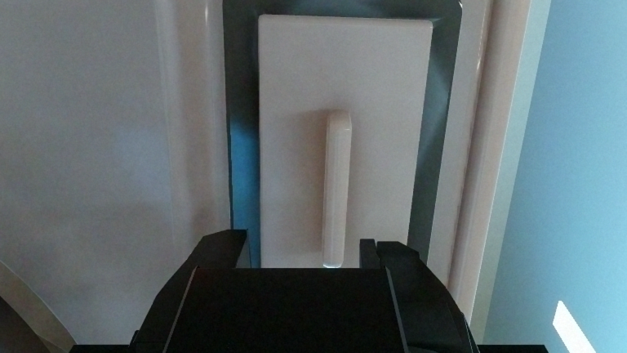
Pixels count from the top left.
(1) At what distance from the camera does the spot at pixel <148, 110> appear? Roughly is fine. Reply in plain English.
Solution: It's 0.15 metres away.
(2) Report the depth value at the washing machine soap drawer at pixel <317, 138>. Roughly is fine. Reply in plain English.
Solution: Roughly 0.16 metres.
(3) I'd like the distance from the camera to the spot at pixel <403, 230>. Roughly is fine. Reply in plain English.
Solution: Its depth is about 0.18 metres.
(4) depth of the spot at pixel <184, 161>
Roughly is fine. Reply in plain English.
Solution: Maybe 0.16 metres.
(5) How far is the spot at pixel <87, 68> away from the washing machine soap drawer at pixel <317, 138>? Roughly is fine. Reply in plain English.
Solution: Roughly 0.07 metres in a straight line.
(6) Not the pixel distance, the real one: how far is the spot at pixel <238, 64> from the spot at pixel <415, 151>? Roughly is fine. Reply in plain English.
Solution: Around 0.06 metres.
